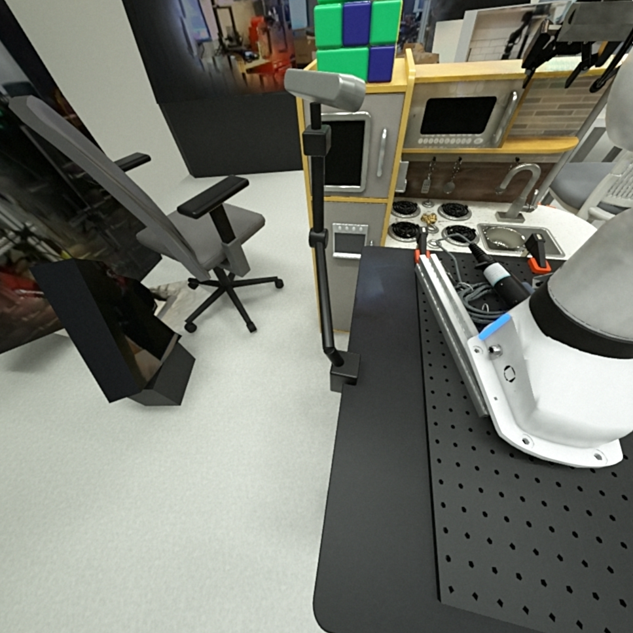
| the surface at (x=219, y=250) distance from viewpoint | 103.0 centimeters |
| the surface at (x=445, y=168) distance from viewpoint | 93.6 centimeters |
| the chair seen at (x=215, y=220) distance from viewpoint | 87.1 centimeters |
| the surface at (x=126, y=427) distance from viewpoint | 111.8 centimeters |
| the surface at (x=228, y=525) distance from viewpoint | 87.2 centimeters |
